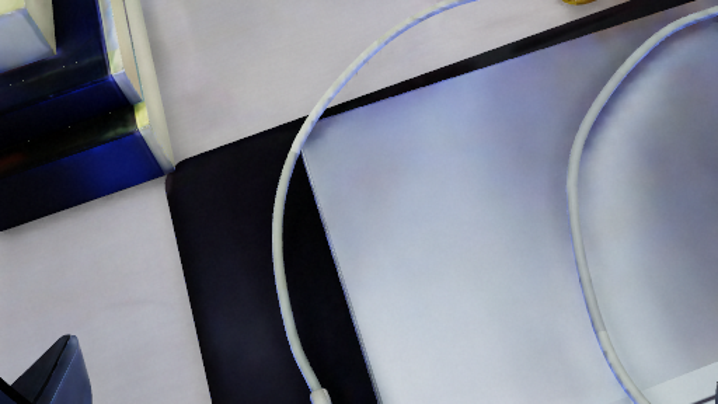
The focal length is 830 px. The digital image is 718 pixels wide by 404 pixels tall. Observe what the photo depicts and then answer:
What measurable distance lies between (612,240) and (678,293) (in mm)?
25

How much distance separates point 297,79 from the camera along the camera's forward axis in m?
0.344

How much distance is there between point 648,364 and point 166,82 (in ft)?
0.742

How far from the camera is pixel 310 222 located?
0.302 meters

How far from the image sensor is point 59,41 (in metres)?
0.310

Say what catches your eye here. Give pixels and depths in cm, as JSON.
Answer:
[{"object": "white charging cable", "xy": [633, 393], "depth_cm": 22.4}]

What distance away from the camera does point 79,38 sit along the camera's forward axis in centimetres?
30.9

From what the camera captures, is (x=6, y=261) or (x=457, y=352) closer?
(x=457, y=352)

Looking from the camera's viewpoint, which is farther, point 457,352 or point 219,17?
point 219,17

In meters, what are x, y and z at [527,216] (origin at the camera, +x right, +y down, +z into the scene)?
(0.053, 0.005, 0.262)

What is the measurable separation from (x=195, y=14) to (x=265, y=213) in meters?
0.119

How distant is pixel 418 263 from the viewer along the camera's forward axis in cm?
25.9

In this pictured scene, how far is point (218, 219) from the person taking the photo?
0.309 metres

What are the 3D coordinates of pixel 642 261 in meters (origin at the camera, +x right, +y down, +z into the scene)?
(0.084, 0.018, 0.248)

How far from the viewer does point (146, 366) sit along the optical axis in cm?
28.5

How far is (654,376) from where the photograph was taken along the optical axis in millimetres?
229

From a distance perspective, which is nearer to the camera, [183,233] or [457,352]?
[457,352]

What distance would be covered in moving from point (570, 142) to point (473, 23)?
0.091 metres
